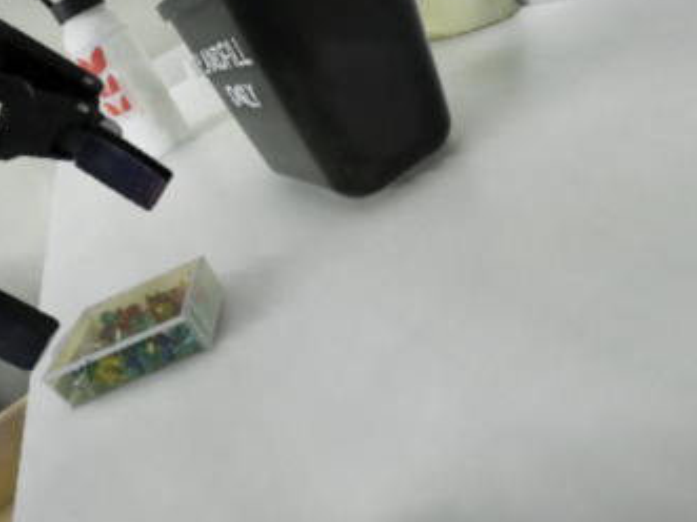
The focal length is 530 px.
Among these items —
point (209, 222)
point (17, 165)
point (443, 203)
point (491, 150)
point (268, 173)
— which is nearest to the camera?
point (443, 203)

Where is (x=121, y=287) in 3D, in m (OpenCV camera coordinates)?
(-0.186, 0.021, 0.423)

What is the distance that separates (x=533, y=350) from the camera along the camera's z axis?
19.4 centimetres

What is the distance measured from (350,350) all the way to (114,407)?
0.140m

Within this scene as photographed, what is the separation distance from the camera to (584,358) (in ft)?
0.598

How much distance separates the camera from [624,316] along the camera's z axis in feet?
0.622

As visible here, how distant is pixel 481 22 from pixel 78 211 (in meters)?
0.588

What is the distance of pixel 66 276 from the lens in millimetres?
510

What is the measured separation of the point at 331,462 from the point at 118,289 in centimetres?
29.7

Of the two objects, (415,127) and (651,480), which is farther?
(415,127)

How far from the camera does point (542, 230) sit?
0.818ft

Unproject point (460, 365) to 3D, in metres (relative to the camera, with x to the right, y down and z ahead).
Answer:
(0.042, 0.040, 0.203)

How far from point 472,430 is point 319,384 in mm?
74

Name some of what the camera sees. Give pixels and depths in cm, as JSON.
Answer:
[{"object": "black landfill bin", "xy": [365, 99], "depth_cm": 31.6}, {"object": "white water bottle", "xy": [154, 125], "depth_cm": 77.5}]

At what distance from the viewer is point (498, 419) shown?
0.177m

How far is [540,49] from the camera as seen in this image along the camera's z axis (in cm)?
45.6

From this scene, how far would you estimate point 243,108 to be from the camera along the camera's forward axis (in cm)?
38.7

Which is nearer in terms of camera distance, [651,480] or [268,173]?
[651,480]
